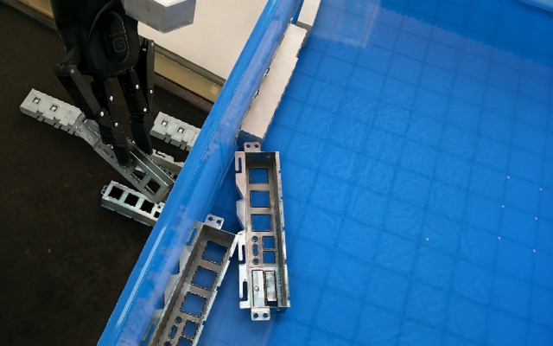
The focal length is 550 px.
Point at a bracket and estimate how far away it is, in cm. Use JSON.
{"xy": [291, 40], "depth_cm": 49.1}
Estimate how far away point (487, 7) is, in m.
0.583
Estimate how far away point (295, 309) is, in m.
0.403
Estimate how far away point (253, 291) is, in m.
0.401
